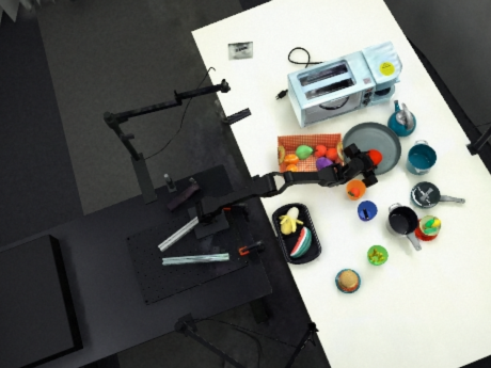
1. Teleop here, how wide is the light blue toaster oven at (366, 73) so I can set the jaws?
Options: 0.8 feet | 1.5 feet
0.8 feet
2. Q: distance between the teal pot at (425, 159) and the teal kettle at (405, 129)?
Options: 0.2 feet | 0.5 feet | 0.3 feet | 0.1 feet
0.5 feet
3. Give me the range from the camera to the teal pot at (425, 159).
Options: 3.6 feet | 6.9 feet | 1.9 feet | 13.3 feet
6.9 feet
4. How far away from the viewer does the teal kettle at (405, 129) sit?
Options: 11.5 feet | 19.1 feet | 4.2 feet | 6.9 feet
6.9 feet
